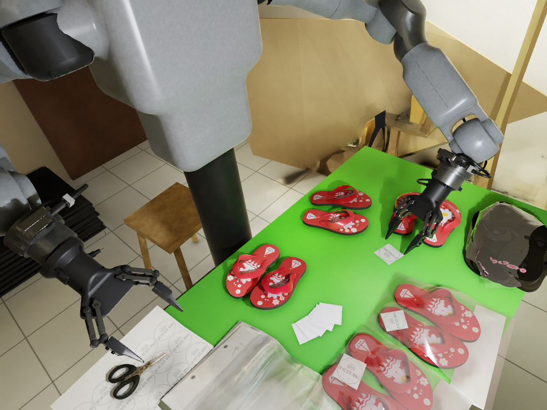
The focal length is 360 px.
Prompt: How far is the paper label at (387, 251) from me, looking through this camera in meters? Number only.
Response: 0.88

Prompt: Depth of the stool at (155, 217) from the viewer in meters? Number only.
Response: 1.54

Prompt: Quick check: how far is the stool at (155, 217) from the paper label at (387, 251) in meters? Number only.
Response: 1.02

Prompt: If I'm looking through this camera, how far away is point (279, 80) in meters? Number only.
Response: 1.89

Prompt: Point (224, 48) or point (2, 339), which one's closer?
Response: point (224, 48)

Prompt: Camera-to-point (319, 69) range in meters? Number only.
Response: 1.70

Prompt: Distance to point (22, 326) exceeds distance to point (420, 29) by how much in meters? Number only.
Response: 0.88

